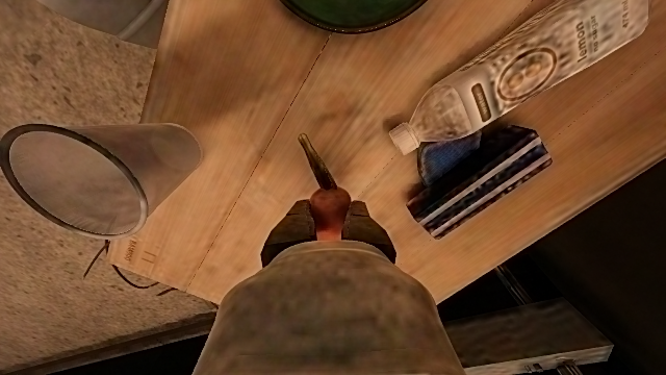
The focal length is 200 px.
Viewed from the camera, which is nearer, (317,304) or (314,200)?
(317,304)

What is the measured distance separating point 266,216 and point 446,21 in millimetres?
331

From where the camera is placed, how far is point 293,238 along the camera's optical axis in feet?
0.408

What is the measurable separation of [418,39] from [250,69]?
187 millimetres

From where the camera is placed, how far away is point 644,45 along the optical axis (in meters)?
0.217

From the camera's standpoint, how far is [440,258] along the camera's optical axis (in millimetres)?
365

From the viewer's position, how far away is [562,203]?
1.017 feet

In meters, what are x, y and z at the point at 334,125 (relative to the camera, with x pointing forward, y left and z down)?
(0.257, -0.002, -0.079)

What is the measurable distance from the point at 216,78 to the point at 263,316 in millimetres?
262

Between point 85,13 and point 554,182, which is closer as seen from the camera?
point 554,182

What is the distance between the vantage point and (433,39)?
0.216m

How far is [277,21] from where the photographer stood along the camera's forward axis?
0.209 metres

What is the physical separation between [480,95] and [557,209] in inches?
10.82

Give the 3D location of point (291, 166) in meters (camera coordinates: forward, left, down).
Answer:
(0.283, 0.058, -0.030)

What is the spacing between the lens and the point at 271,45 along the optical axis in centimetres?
21.9

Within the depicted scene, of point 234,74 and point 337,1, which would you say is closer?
point 337,1

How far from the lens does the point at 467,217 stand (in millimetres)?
259
